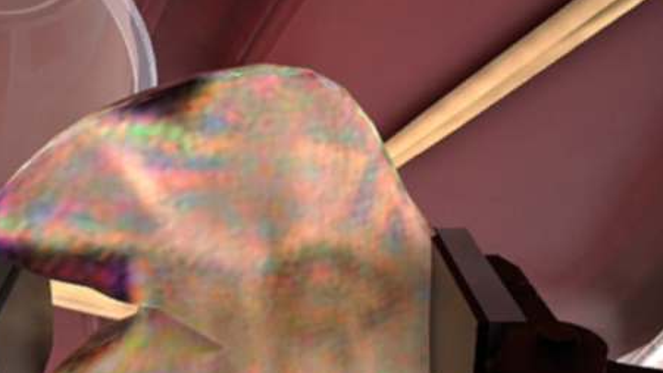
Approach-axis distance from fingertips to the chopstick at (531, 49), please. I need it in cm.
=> 10.9 centimeters.
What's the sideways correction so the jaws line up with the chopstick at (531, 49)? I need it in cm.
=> Right by 8.3 centimeters.
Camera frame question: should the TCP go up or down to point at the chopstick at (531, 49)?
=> Up.
